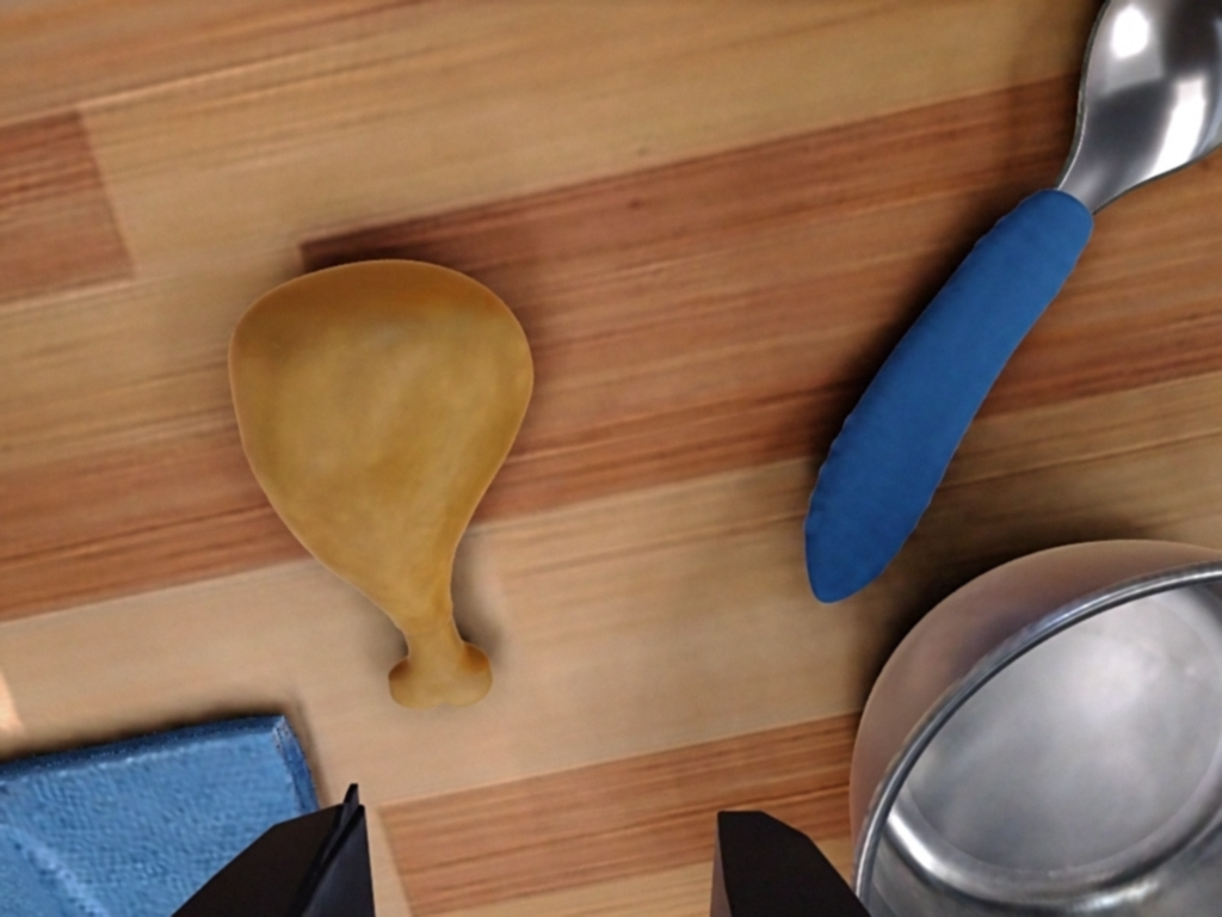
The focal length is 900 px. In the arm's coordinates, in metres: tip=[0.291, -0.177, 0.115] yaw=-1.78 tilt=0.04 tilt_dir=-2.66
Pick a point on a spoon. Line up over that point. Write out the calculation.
Spoon: at (956, 357)
Spot straight below the gripper: (556, 627)
Offset right in the image: about 0.076 m
Offset up in the image: about 0.058 m
Image right, in the arm's axes = (cos(yaw), sin(yaw)) = (cos(-1.78), sin(-1.78)) = (-0.208, -0.978)
Image up, in the arm's axes = (-sin(yaw), cos(yaw)) = (0.978, -0.208)
Move = offset right * image right + offset up * image up = 0.076 * (-0.208, -0.978) + 0.058 * (0.978, -0.208) = (0.041, -0.086) m
New position = tip + move = (0.291, -0.177) + (0.041, -0.086) = (0.332, -0.263) m
Distance to move = sqrt(0.041^2 + (-0.086)^2) = 0.095 m
Lined up before moving (within 0.02 m)? 0.095 >= 0.02, so no
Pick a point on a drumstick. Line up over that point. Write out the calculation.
Drumstick: at (384, 358)
Spot straight below the gripper: (556, 627)
Offset right in the image: about -0.023 m
Offset up in the image: about 0.062 m
Image right, in the arm's axes = (cos(yaw), sin(yaw)) = (cos(-1.78), sin(-1.78)) = (-0.208, -0.978)
Image up, in the arm's axes = (-sin(yaw), cos(yaw)) = (0.978, -0.208)
Move = offset right * image right + offset up * image up = -0.023 * (-0.208, -0.978) + 0.062 * (0.978, -0.208) = (0.065, 0.010) m
New position = tip + move = (0.291, -0.177) + (0.065, 0.010) = (0.356, -0.167) m
Distance to move = sqrt(0.065^2 + 0.010^2) = 0.066 m
Lined up before moving (within 0.02 m)? 0.066 >= 0.02, so no
